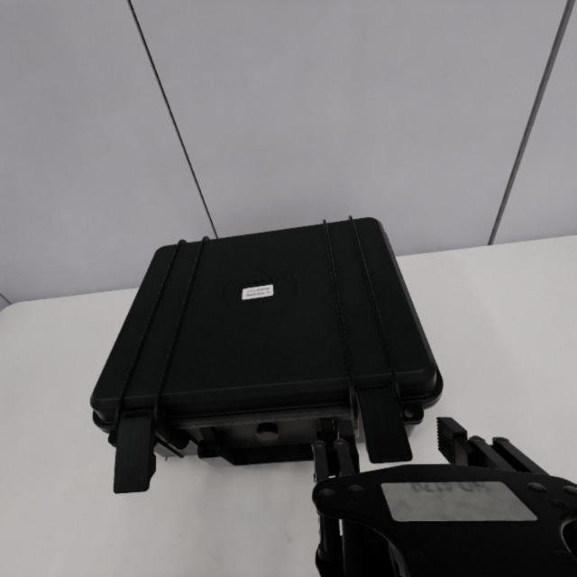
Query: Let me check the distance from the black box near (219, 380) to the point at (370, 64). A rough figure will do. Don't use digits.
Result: Thirty-four centimetres
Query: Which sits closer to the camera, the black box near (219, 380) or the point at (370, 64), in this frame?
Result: The black box near (219, 380)
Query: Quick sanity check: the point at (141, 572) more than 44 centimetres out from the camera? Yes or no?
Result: No
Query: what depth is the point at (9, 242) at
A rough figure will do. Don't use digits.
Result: Fifty centimetres
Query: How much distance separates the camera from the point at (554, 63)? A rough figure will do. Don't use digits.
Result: Thirty-four centimetres
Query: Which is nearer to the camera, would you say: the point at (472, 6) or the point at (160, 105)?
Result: The point at (472, 6)
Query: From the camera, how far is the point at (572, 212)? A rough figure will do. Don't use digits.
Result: Forty-six centimetres
